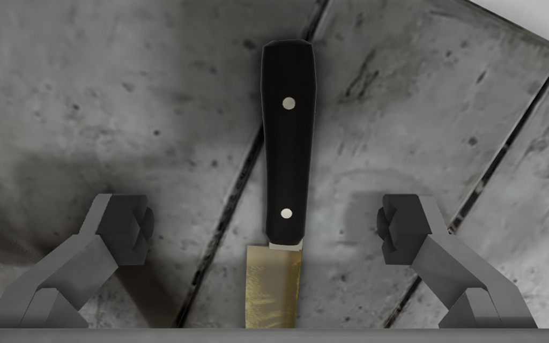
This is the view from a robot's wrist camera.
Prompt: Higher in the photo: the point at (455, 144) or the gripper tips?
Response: the point at (455, 144)

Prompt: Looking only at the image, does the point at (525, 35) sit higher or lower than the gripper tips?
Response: higher

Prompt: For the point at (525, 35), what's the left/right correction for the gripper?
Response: right: 8.8 centimeters

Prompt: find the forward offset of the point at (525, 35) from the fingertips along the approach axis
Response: 4.0 centimeters

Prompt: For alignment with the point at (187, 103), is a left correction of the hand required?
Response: yes

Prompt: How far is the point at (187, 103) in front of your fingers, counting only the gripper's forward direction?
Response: 2.9 centimeters

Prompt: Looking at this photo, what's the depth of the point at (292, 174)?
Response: 12.5 centimeters

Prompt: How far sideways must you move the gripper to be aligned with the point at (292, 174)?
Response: right: 0.9 centimeters

